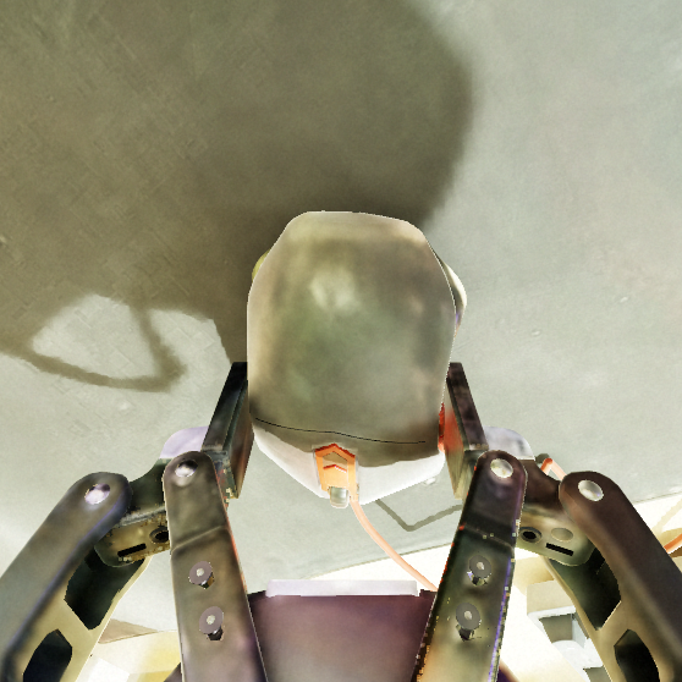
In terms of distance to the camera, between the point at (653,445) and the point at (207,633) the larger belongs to the point at (653,445).
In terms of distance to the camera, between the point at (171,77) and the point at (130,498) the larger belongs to the point at (171,77).
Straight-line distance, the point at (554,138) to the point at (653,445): 0.14 meters.
